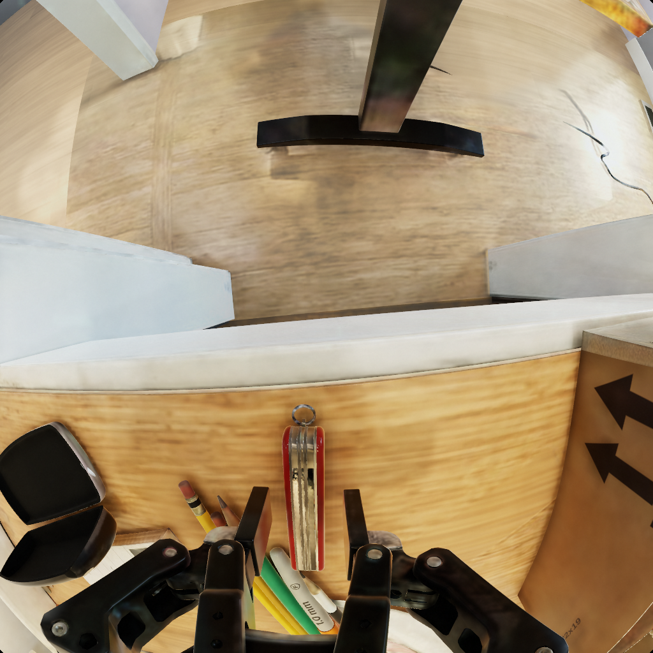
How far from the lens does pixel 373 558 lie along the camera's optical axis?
7.9cm

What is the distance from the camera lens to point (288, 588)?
151 mm

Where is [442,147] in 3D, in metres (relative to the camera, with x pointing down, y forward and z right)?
(-0.483, 0.721, 0.312)

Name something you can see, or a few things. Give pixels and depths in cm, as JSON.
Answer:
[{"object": "long yellow pencil", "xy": [206, 526], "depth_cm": 14.1}, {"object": "black glasses case", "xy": [43, 474], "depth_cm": 14.7}, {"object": "red pocketknife", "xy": [302, 540], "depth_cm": 12.9}]

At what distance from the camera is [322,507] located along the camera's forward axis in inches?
5.03

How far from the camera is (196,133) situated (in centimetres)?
80.9

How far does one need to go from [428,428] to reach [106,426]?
0.568 ft

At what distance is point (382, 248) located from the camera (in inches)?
33.59

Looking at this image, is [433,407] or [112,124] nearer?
[433,407]

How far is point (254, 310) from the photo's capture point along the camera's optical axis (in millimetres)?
876

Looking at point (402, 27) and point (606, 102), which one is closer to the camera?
point (402, 27)

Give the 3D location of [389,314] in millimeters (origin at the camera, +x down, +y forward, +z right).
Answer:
(-10, 265, 53)

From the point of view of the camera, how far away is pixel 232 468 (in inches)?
5.70

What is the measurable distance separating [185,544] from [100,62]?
64.15 inches

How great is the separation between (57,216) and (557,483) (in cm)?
143.9

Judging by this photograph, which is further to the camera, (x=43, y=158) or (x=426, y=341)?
(x=43, y=158)

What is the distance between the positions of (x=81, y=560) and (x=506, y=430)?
0.235 metres

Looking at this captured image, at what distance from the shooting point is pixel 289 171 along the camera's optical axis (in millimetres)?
827
